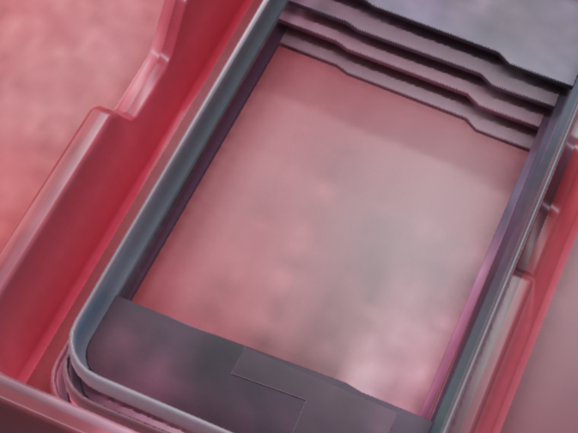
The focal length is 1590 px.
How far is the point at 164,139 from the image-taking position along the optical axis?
1.266 feet

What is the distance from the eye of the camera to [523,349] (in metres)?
0.360

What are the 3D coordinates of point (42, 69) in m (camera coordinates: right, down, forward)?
(-0.061, -0.037, 0.395)

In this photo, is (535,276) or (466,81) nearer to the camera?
(535,276)

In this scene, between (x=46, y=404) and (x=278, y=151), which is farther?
(x=278, y=151)

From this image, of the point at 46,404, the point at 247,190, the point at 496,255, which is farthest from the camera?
the point at 247,190

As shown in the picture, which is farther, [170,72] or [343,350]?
[170,72]

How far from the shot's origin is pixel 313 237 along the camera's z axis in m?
0.374

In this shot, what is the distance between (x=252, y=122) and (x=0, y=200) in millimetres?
65

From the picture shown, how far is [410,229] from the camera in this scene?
1.239 ft

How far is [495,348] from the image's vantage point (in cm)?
32.7

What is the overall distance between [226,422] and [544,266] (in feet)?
0.292

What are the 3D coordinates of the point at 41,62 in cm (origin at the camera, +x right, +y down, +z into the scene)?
(-6.2, -3.9, 39.6)

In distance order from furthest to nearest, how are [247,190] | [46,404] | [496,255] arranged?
[247,190]
[496,255]
[46,404]

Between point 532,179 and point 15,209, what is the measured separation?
0.395 feet

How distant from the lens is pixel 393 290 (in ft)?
1.207

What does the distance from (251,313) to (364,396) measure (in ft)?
0.157

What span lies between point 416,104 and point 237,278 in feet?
0.227

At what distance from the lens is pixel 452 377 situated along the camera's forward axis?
12.89 inches

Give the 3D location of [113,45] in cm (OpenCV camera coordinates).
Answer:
(-4.4, -4.3, 40.1)

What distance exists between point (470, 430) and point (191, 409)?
0.182ft

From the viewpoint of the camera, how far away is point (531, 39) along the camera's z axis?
380mm

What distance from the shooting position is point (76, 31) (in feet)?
1.321
